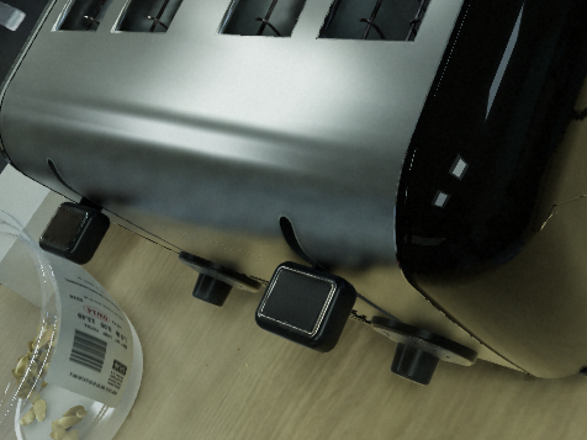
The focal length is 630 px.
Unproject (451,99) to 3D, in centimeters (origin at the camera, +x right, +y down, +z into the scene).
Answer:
(4.4, -3.4, 17.1)

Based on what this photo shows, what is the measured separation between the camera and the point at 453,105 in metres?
0.170

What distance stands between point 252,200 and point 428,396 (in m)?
0.180

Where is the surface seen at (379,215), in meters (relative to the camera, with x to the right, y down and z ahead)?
(0.025, -0.002, 0.178)

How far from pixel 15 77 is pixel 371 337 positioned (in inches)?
9.03

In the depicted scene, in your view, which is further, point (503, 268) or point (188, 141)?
point (188, 141)

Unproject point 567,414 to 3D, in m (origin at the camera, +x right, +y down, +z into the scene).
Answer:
(0.131, 0.093, 0.291)

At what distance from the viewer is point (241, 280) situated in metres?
0.364

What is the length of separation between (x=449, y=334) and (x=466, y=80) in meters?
0.120

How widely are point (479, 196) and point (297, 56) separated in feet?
0.270

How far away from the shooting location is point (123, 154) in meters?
0.253

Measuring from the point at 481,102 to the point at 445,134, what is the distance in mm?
14

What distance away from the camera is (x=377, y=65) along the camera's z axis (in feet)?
0.623

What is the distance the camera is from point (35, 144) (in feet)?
0.979

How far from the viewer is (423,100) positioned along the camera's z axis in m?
0.175

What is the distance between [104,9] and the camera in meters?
0.337

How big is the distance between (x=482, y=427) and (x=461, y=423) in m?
0.011

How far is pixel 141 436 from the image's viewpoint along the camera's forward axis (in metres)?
0.433

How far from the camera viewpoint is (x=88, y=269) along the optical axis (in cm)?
53.5
